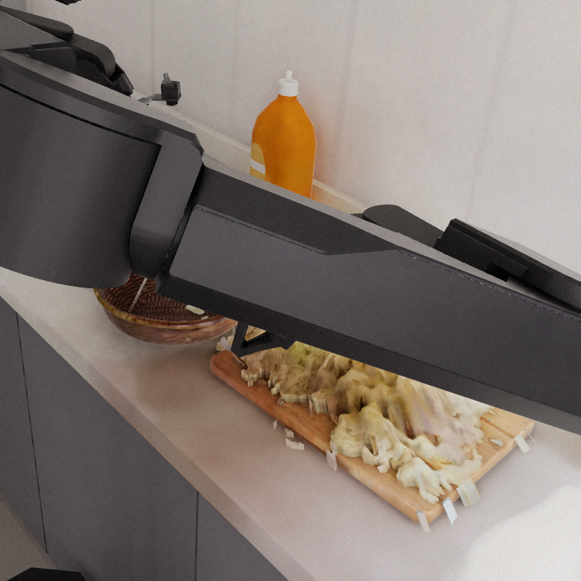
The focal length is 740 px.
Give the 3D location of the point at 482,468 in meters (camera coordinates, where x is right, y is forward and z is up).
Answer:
(0.218, 0.845, -0.202)

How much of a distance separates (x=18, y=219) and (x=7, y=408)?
3.740ft

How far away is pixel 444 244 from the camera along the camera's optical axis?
621 millimetres

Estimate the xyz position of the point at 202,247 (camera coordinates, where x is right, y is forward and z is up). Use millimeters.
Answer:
(-51, 434, 25)

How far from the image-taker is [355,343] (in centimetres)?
47.5

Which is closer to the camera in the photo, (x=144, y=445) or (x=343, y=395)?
(x=343, y=395)

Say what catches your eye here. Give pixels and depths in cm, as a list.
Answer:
- wooden cutting board [311,431]: 87.2 cm
- orange soap bottle [291,142]: 130.7 cm

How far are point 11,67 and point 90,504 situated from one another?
99.6 cm

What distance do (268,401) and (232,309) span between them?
0.469 m

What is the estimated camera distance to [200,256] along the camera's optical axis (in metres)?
0.435

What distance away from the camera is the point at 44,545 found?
1533mm

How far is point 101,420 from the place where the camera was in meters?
1.094

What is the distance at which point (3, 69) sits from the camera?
0.388 metres

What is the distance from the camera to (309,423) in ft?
2.900

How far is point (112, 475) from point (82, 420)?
0.097 meters

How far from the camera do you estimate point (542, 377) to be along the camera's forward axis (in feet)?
1.649

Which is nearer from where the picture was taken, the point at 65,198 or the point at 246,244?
the point at 65,198

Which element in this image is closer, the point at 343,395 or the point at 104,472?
the point at 343,395
